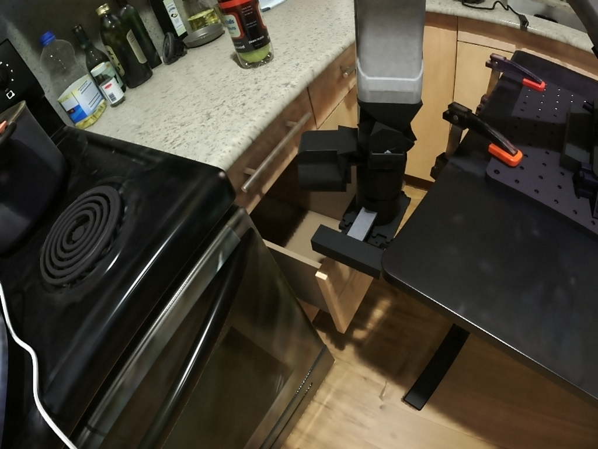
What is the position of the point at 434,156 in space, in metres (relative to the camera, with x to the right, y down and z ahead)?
(0.533, -0.268, 1.125)

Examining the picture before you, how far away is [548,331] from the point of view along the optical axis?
0.633 ft

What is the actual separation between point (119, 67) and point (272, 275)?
678 millimetres

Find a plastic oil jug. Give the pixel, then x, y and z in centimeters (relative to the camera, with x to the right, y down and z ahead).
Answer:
[82,92], at (-52.8, -32.3, 58.1)

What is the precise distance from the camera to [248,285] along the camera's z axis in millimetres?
395

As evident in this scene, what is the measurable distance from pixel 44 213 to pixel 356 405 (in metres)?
1.036

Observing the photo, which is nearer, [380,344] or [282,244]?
[282,244]

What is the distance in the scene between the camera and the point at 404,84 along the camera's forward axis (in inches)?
8.84

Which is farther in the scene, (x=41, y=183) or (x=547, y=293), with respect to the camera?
(x=41, y=183)

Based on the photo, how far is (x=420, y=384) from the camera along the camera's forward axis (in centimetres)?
82.9

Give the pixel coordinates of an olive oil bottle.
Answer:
(128, 58)

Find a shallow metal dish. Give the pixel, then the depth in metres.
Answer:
(195, 41), 0.745 metres

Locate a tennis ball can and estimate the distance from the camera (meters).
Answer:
(237, 22), 0.471 meters

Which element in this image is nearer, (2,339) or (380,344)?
(2,339)

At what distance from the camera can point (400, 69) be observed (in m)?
0.218

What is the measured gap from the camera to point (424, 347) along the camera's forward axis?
3.199 feet

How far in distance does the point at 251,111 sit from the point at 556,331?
481 mm

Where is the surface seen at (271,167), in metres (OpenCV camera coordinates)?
(-0.049, -0.103, 0.555)

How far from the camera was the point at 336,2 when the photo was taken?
778 mm

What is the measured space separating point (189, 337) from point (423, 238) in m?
0.271

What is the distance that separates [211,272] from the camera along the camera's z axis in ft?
1.048
